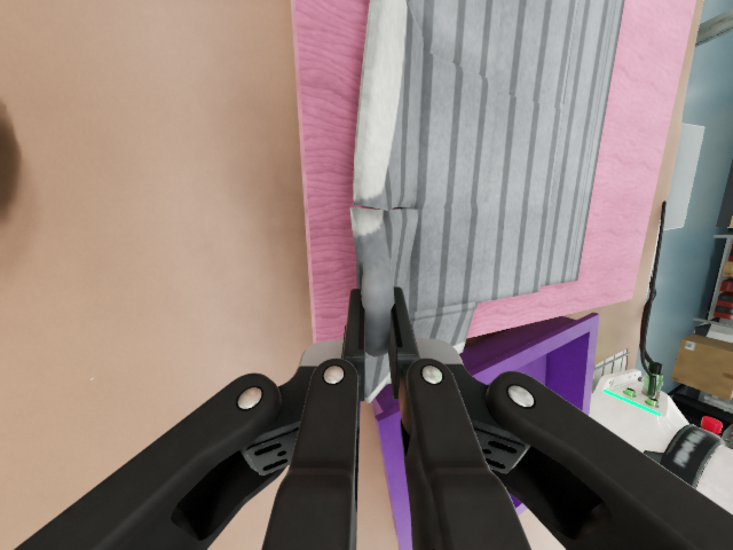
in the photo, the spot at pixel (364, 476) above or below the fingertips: Below.
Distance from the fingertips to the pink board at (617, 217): 35.3 cm.
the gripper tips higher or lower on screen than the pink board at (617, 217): Lower.
